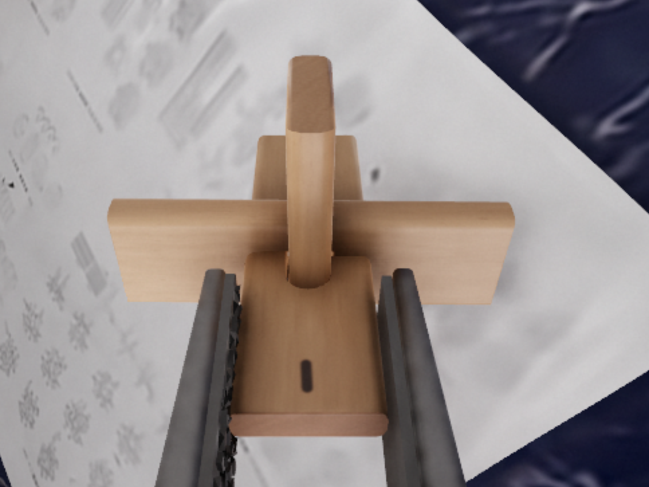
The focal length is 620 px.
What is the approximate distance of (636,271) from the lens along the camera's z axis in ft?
0.520

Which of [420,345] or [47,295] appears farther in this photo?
[47,295]

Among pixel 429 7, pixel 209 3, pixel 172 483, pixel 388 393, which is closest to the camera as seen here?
pixel 172 483

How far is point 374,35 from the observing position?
0.202m

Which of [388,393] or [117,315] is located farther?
[117,315]

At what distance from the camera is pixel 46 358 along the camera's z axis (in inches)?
11.44

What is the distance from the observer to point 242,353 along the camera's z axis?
122 mm

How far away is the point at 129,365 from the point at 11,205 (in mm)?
118

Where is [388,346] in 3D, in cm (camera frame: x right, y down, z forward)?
(1.2, 1.9, 11.9)

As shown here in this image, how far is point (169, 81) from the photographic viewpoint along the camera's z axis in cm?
25.3

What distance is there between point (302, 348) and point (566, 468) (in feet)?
0.296

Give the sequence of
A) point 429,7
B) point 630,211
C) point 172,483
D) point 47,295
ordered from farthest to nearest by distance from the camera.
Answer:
point 47,295, point 429,7, point 630,211, point 172,483

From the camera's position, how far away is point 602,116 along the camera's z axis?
0.546 ft

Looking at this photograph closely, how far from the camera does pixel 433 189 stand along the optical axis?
189mm

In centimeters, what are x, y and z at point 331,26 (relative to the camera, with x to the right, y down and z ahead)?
(0.3, -7.5, 21.1)

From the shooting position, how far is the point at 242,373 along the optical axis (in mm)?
118

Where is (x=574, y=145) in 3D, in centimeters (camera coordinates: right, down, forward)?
(6.7, -2.6, 16.8)

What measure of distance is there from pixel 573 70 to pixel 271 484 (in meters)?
0.162

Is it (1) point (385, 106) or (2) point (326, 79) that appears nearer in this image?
(2) point (326, 79)

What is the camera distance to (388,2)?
0.655 feet

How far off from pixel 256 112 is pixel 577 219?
0.387 ft

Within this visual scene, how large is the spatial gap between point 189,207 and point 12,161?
22.1 centimetres

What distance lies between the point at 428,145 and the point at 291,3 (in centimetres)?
7.8
